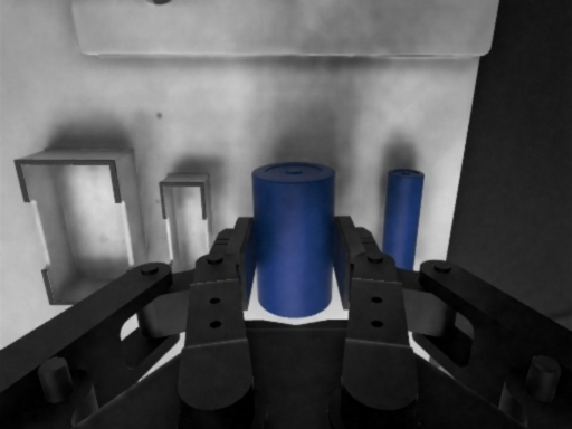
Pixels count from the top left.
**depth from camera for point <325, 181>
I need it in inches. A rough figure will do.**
about 6 in

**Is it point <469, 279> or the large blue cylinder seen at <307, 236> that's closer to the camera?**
point <469, 279>

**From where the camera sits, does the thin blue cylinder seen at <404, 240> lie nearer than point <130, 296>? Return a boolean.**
false

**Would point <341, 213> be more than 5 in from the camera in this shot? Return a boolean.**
true

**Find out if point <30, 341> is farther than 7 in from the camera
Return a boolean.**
false

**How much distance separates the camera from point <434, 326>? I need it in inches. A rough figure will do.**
about 4 in

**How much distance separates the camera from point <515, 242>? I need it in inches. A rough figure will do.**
about 7 in

